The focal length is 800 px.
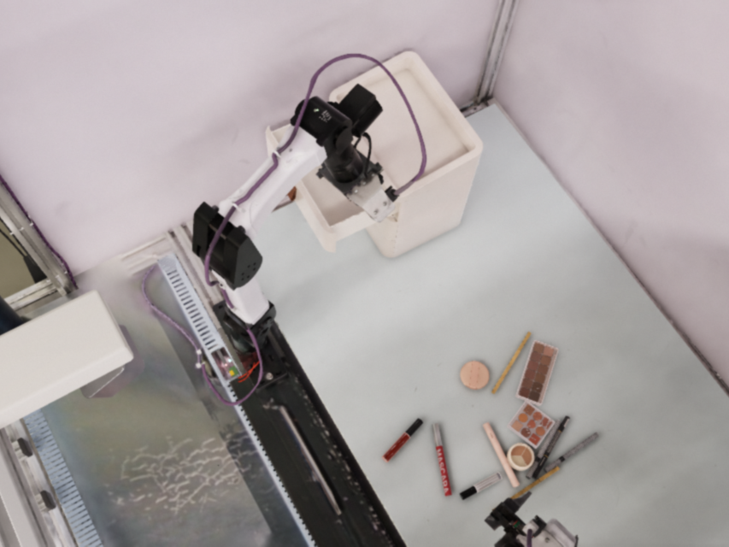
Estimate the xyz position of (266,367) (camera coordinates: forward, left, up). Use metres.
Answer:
(1.547, 0.191, -0.183)

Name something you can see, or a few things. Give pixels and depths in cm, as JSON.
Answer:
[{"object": "small square palette", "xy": [522, 421], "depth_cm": 153.6}, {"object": "brown eyeshadow palette", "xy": [543, 363], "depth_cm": 158.8}]

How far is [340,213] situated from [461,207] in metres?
0.272

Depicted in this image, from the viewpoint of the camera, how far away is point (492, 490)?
149.0 cm

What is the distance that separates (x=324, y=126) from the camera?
3.912 ft

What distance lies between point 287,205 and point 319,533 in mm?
688

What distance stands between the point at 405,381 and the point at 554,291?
375 mm

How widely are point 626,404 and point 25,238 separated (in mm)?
1176

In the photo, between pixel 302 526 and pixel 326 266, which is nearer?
pixel 302 526

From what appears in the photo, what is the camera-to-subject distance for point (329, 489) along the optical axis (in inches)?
58.21

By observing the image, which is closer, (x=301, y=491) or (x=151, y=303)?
(x=301, y=491)

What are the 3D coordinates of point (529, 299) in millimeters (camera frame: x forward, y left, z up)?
(1660, -344, -54)

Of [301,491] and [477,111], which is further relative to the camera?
[477,111]

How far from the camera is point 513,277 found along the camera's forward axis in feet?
5.514

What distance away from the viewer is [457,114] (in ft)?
4.949

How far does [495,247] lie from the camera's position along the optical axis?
1709 millimetres

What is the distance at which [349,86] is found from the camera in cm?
155.4

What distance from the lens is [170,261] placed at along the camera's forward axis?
5.463 ft
